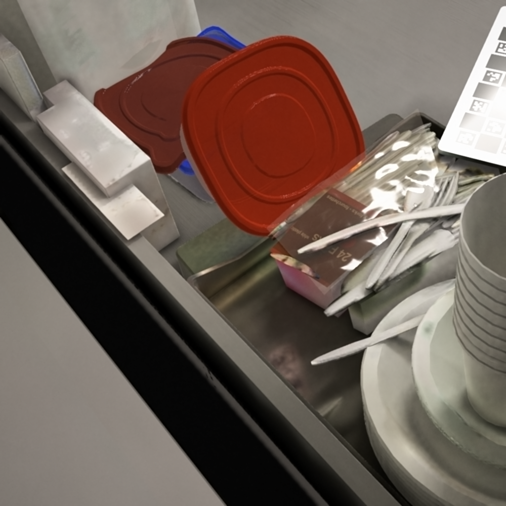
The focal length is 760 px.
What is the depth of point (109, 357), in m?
1.856
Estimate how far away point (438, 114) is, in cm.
85.4
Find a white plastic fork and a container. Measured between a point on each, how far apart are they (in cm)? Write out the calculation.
White plastic fork: pixel (446, 238), depth ≈ 62.4 cm
Container: pixel (136, 197), depth ≈ 70.2 cm
Gap across the image ≈ 26.8 cm
Depth gap = 70.2 - 62.4 = 7.8 cm
Straight-line distance = √(gap across the image² + depth gap²) = √(26.8² + 7.8²) = 27.9 cm
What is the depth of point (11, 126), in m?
0.831
